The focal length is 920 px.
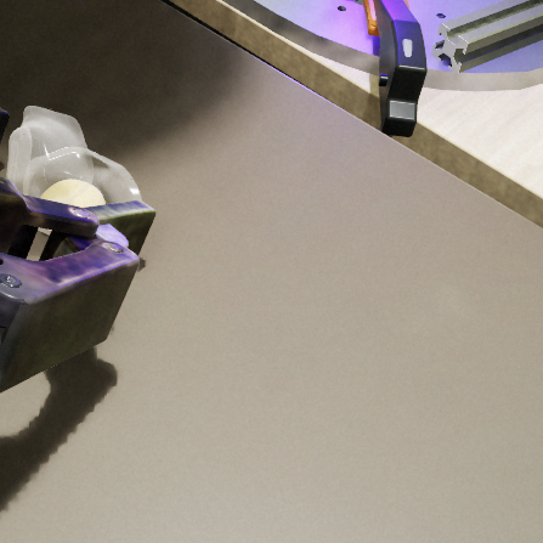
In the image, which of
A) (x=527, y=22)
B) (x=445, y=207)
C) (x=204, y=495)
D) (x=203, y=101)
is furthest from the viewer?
(x=527, y=22)

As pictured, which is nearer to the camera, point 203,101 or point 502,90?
point 203,101

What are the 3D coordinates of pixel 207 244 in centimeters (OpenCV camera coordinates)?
(-2.3, -1.0, 32.7)

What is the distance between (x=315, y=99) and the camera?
39.0cm

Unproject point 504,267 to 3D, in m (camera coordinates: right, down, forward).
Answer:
(0.084, -0.002, 0.338)

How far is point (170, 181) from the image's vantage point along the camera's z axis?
0.346 metres

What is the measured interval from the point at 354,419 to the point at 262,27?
0.286 m

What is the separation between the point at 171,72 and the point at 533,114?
7.91 inches

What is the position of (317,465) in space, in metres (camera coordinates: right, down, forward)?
(0.013, 0.057, 0.275)

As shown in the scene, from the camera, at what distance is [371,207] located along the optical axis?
351 mm

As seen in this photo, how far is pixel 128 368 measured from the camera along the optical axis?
28.9cm

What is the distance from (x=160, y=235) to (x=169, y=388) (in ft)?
0.213

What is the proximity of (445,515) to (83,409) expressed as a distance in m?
0.110

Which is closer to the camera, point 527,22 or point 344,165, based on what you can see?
point 344,165

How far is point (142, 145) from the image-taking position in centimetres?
35.8

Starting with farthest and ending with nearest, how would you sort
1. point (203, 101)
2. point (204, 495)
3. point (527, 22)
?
point (527, 22) > point (203, 101) > point (204, 495)

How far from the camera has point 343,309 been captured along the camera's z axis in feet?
1.036

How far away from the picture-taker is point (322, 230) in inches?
13.36

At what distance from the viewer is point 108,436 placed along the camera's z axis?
10.72 inches

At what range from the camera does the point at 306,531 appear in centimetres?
26.1

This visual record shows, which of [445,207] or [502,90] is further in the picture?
[502,90]

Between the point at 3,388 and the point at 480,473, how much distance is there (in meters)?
0.145

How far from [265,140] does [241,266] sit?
6.9 centimetres
